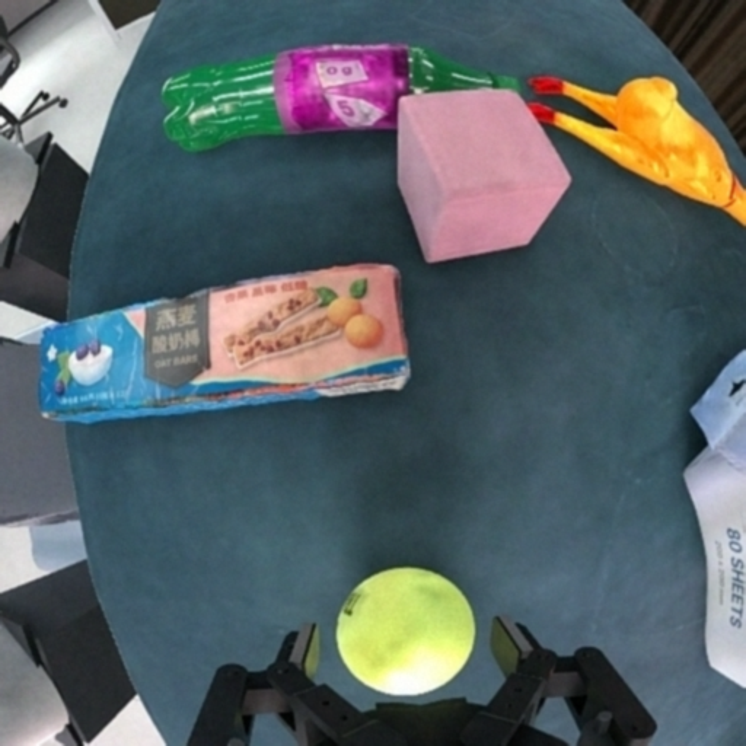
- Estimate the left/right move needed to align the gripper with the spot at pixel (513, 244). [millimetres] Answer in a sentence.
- Lining my fingers up with the spot at pixel (513, 244) takes a sideways move of 69 millimetres right.
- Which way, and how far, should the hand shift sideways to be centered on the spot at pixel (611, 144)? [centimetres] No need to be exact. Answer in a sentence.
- The side-to-side move that centers the gripper on the spot at pixel (611, 144) is 16 centimetres right.
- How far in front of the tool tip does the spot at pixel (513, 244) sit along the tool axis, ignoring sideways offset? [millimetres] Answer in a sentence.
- The along-axis distance from the fingertips to the spot at pixel (513, 244) works out to 24 millimetres.
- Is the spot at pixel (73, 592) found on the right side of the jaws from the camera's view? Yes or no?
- No
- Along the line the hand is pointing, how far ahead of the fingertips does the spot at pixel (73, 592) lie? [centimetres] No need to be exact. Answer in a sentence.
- For the fingertips to be even with the spot at pixel (73, 592), the arm must advance 15 centimetres.
